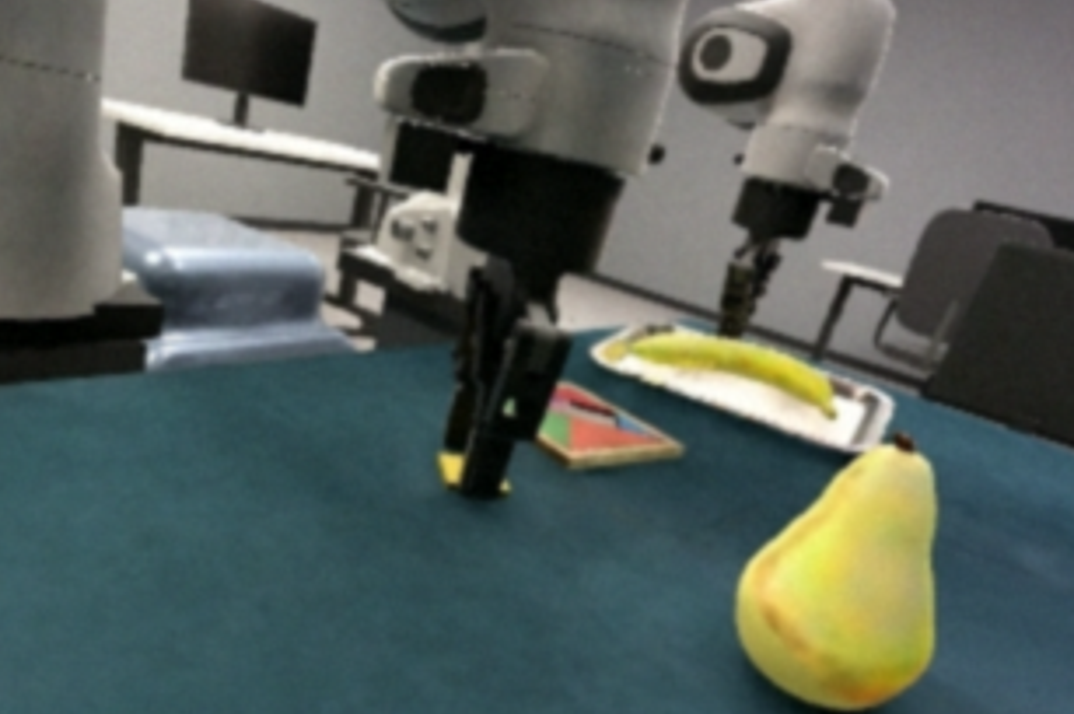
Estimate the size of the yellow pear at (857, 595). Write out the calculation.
Actual span ≈ 8.3 cm
Opposite edges: (771, 678), (933, 522)
Span in pixels = √((933 − 771)² + (678 − 522)²) = 225 px
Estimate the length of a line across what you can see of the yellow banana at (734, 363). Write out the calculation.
Actual span ≈ 17.2 cm
Opposite edges: (649, 336), (832, 394)
Span in pixels = √((832 − 649)² + (394 − 336)²) = 192 px
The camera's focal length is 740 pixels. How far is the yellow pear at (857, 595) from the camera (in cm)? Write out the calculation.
Depth = focal length × actual span / span in pixels = 740 × 8.3 / 225 = 27.3 cm
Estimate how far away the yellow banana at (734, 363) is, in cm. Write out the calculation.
Depth = focal length × actual span / span in pixels = 740 × 17.2 / 192 = 66.3 cm
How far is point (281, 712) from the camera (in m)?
0.227
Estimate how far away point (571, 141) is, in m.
0.311
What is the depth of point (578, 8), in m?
0.296
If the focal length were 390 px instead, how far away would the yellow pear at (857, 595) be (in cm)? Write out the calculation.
Depth = focal length × actual span / span in pixels = 390 × 8.3 / 225 = 14.4 cm
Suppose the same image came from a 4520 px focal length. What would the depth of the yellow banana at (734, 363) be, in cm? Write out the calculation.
Depth = focal length × actual span / span in pixels = 4520 × 17.2 / 192 = 404.9 cm
